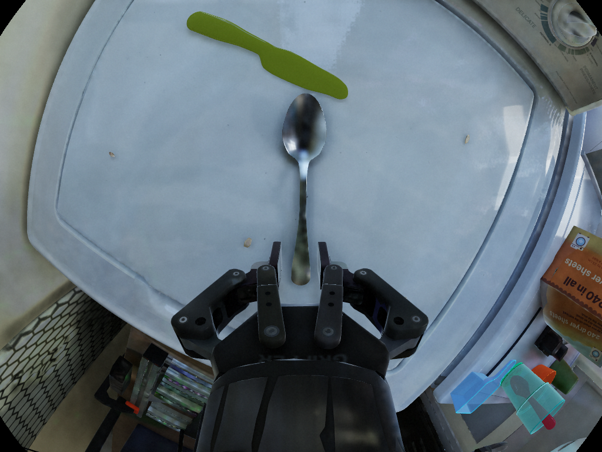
Move the jaws to point at the spot at (217, 77): how far each way?
(A) 7.3 cm left, 14.7 cm down
(B) 7.3 cm left, 14.7 cm up
(C) 7.3 cm right, 14.7 cm up
(D) 7.3 cm right, 14.7 cm down
Answer: (B) 7.3 cm left, 14.7 cm up
Move the jaws to point at the silver metal spoon at pixel (307, 119): how far each way?
(A) 0.6 cm right, 10.4 cm up
(B) 0.6 cm right, 10.4 cm down
Answer: (A) 0.6 cm right, 10.4 cm up
Move the jaws to point at the green flat utensil at pixel (202, 22): how far each way?
(A) 9.1 cm left, 20.9 cm down
(B) 9.1 cm right, 20.9 cm down
(C) 9.1 cm left, 20.9 cm up
(D) 9.1 cm right, 20.9 cm up
Answer: (C) 9.1 cm left, 20.9 cm up
Move the jaws to point at the spot at (98, 190): how far each way?
(A) 22.3 cm right, 5.4 cm down
(B) 22.3 cm left, 5.4 cm down
(C) 22.3 cm right, 5.4 cm up
(D) 22.3 cm left, 5.4 cm up
Answer: (D) 22.3 cm left, 5.4 cm up
Move the jaws to point at the spot at (430, 336): how far each way?
(A) 16.6 cm right, 13.5 cm down
(B) 16.6 cm right, 13.5 cm up
(C) 16.6 cm left, 13.5 cm up
(D) 16.6 cm left, 13.5 cm down
Answer: (A) 16.6 cm right, 13.5 cm down
Approach-axis distance from fingertips to the green flat utensil at pixel (202, 22), please.
(A) 10.3 cm
(B) 47.7 cm
(C) 4.8 cm
(D) 22.2 cm
Answer: (C) 4.8 cm
